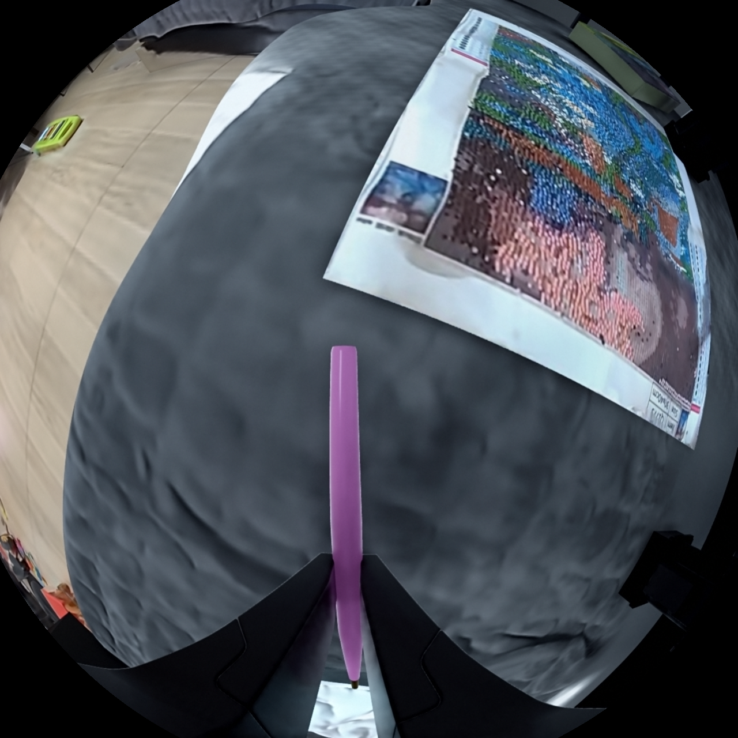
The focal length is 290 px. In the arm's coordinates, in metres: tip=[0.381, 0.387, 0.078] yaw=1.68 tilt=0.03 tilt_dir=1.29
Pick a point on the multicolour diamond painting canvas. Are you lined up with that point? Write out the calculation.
Multicolour diamond painting canvas: at (511, 214)
Where the gripper would land: (351, 492)
Offset right in the image ≈ 0.074 m
Offset up in the image ≈ 0.126 m
Image right, in the arm's axes = (cos(yaw), sin(yaw)) = (cos(1.68), sin(1.68)) = (-0.109, 0.994)
Image up, in the arm's axes = (-sin(yaw), cos(yaw)) = (-0.994, -0.109)
Move = offset right × image right + offset up × image up = 0.074 × (-0.109, 0.994) + 0.126 × (-0.994, -0.109) = (-0.133, 0.060) m
Target = tip + move = (0.381, 0.387) + (-0.133, 0.060) = (0.248, 0.447) m
Length of the move = √((-0.133)² + 0.060²) = 0.146 m
Lined up (within 0.02 m)? 0.146 ≥ 0.02, so no
